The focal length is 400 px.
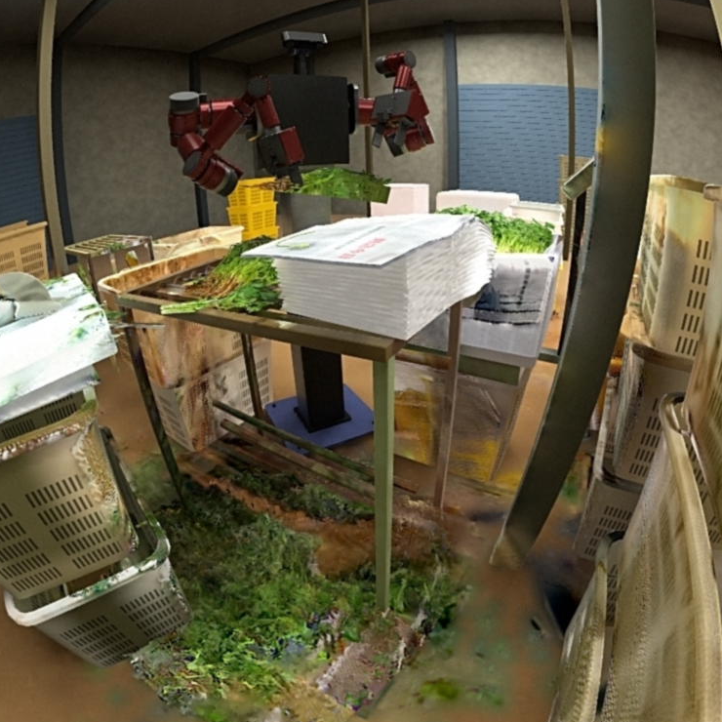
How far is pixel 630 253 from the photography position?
0.544m

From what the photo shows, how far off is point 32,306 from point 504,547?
125.9 cm

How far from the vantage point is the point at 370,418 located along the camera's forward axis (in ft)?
5.578

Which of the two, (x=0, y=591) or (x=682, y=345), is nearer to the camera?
(x=682, y=345)

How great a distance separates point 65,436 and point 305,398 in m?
1.118

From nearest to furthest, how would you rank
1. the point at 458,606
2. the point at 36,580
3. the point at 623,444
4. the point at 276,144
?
the point at 36,580, the point at 623,444, the point at 276,144, the point at 458,606

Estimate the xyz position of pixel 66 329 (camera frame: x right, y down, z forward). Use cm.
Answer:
(-46.9, -4.1, 51.0)

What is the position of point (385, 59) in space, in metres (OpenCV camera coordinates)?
(0.072, -0.875, 0.916)

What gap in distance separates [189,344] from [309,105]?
921 mm

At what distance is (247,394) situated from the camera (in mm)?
1700

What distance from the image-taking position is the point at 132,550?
26.27 inches

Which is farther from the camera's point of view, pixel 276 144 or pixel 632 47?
pixel 276 144

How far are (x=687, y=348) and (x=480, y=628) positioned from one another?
831mm

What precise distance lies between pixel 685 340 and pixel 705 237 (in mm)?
205

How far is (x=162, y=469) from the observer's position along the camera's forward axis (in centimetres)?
142.4

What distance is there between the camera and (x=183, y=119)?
0.968 meters

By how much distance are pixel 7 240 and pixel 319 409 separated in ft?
5.742

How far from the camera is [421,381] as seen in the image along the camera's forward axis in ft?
4.206

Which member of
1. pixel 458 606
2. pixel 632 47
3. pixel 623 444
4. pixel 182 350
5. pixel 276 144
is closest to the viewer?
pixel 632 47

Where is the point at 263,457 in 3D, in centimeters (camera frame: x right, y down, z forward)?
(-38.5, 38.6, 152.0)

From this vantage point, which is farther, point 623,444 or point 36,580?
point 623,444

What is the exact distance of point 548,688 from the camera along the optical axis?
0.653m

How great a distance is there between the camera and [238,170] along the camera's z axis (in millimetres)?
970
